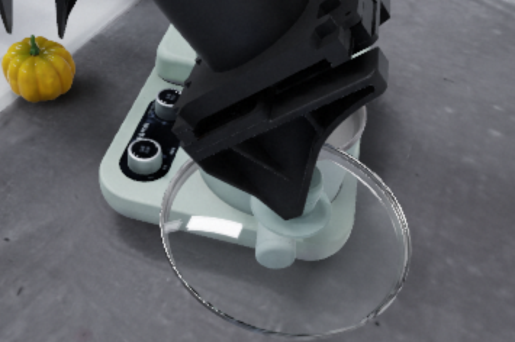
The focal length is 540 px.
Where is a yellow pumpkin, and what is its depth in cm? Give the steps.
Pixel: (25, 65)
Edge pixels: (8, 84), (69, 53)
Apparent span = √((69 - 8)² + (84 - 53)²) = 68 px
Real span ≈ 7.9 cm
Distance = focal length · real span / apparent span = 540 · 7.9 / 68 = 62.7 cm
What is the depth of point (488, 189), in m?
0.678
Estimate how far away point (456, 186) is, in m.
0.674
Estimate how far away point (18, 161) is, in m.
0.603
